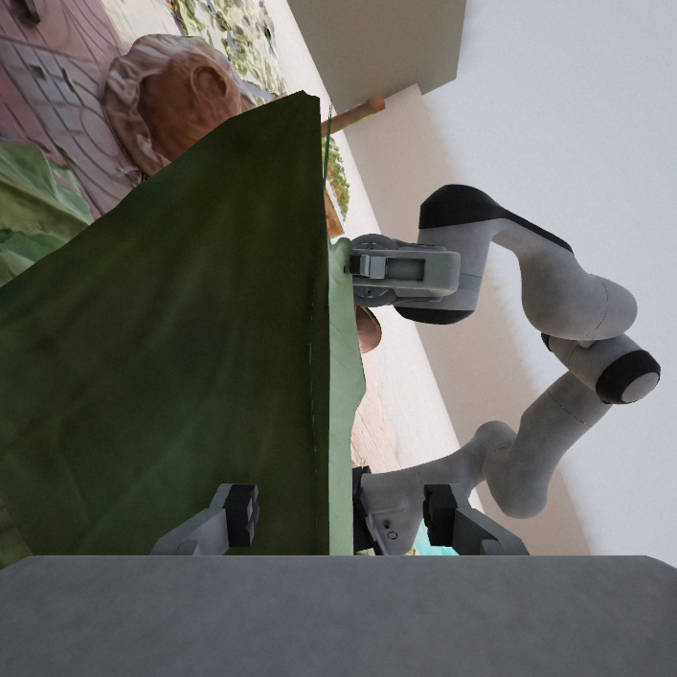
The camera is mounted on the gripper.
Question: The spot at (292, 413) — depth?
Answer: 18.4cm

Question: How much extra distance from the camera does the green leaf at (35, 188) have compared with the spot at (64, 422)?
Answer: 36.3cm

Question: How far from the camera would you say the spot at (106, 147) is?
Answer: 82.4cm

